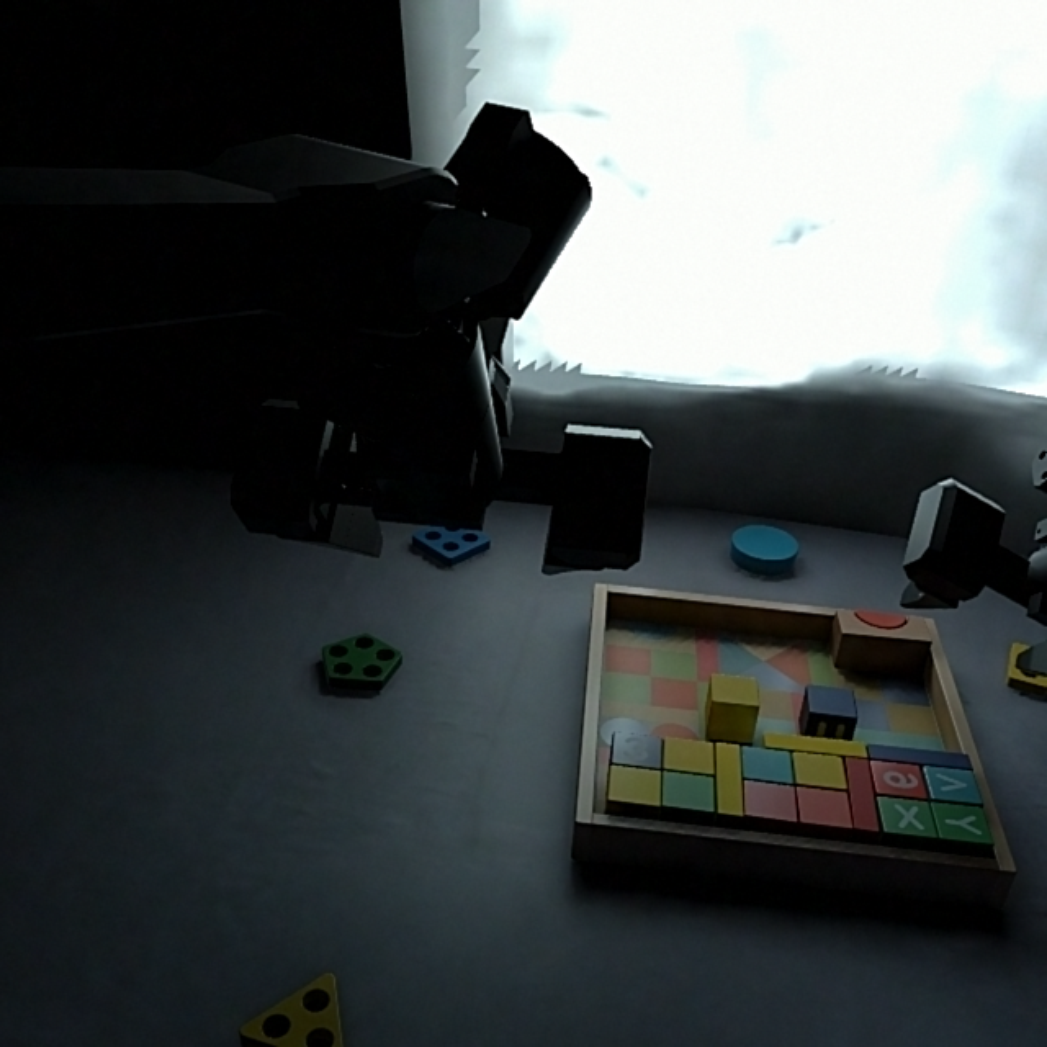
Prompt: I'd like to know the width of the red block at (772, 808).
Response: 0.029 metres

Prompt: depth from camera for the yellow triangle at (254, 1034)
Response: 0.570 metres

